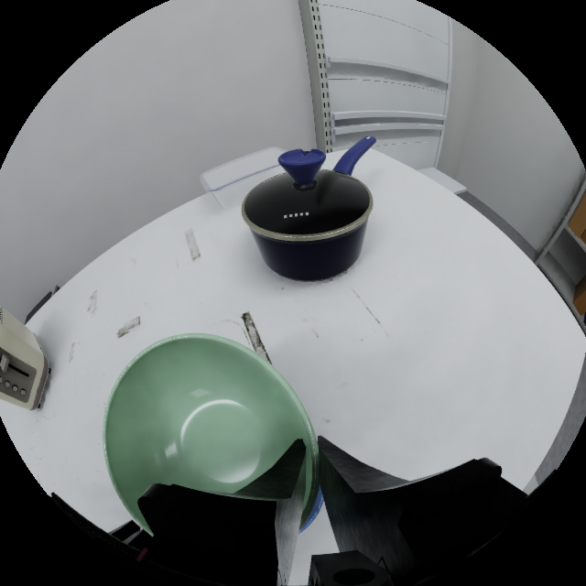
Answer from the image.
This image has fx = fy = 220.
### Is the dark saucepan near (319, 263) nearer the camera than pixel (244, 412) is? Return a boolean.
False

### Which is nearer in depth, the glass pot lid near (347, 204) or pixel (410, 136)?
The glass pot lid near (347, 204)

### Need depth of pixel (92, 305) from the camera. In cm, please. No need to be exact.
33 centimetres

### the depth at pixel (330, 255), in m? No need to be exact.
0.24 metres

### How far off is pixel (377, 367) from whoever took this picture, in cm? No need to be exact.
21 centimetres

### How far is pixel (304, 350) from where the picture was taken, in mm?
237 millimetres

